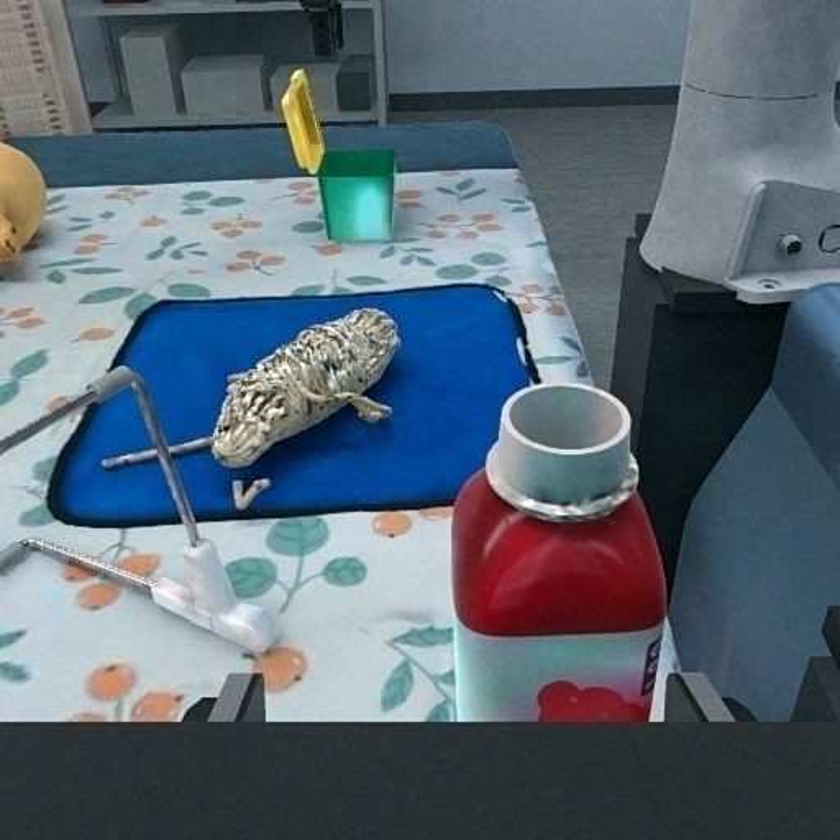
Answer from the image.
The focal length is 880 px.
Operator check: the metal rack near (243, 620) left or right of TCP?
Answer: left
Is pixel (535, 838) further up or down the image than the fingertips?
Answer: down
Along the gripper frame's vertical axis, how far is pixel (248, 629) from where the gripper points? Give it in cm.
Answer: down: 7.1
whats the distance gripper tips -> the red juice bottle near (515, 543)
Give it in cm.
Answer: 4.7
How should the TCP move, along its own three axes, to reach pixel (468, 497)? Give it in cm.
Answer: right: 0.4; up: 2.7; forward: 6.3
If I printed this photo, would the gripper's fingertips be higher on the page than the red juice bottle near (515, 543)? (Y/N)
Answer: N
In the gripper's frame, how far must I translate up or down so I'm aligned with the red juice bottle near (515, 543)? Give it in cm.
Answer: up: 2.2
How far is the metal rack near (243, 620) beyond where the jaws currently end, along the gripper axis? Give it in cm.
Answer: 19.3
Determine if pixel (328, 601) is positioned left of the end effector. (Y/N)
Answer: Y
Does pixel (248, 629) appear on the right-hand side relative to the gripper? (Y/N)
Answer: N
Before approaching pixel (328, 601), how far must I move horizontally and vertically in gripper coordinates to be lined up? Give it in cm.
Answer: left: 5.4; down: 7.2
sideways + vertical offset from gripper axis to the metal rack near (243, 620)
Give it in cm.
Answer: left: 8.9; down: 6.8
